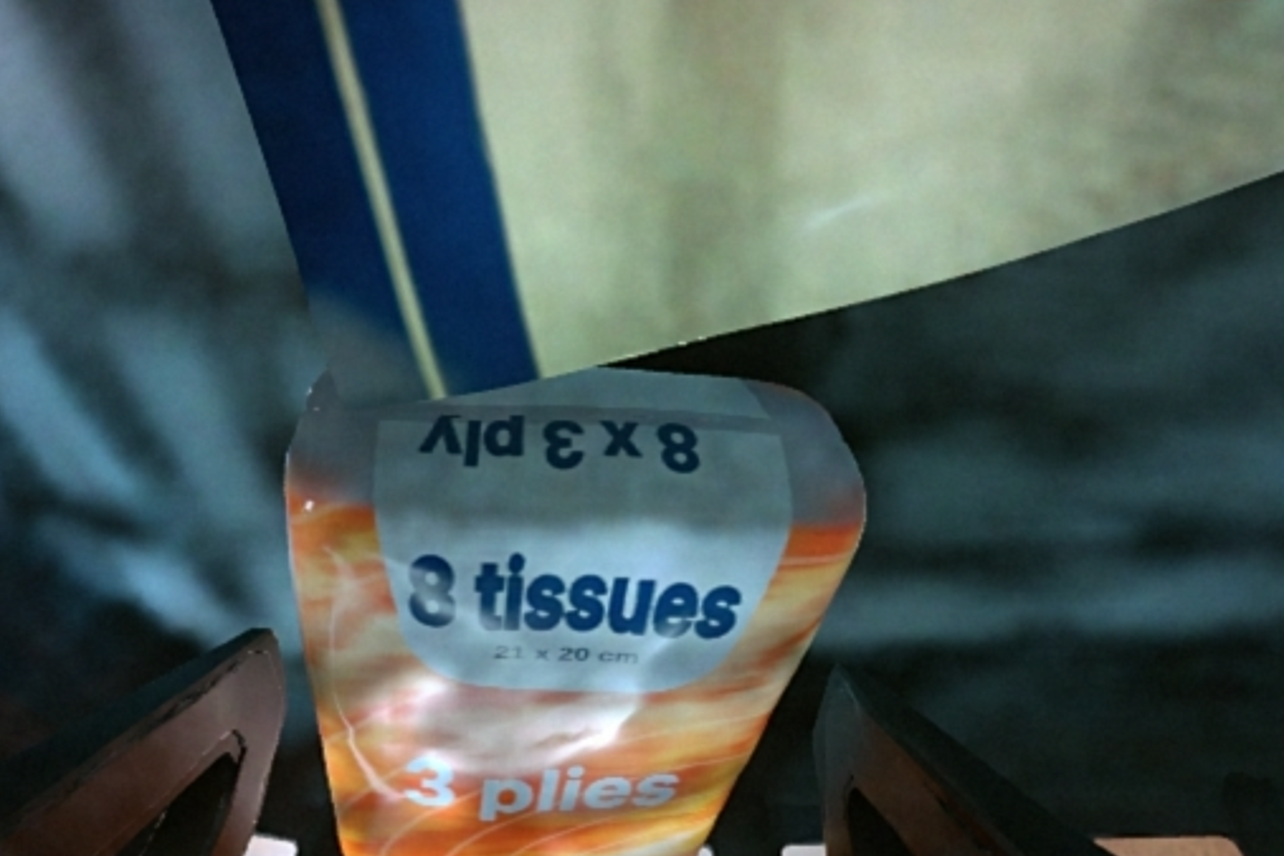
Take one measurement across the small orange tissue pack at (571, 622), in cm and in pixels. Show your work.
True size ≈ 4.9 cm
Endpoints: (299, 619), (820, 625)
Size in pixels = √((820 - 299)² + (625 - 619)²) = 521 px
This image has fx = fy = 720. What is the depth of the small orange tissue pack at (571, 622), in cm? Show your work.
Distance from the camera = focal length · true size / size in pixels = 720 · 4.9 / 521 = 6.8 cm
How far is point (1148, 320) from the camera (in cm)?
7.5
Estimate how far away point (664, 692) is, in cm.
7.3
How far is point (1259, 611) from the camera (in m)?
0.102
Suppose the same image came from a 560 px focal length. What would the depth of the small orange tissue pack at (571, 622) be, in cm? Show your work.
Distance from the camera = focal length · true size / size in pixels = 560 · 4.9 / 521 = 5.3 cm
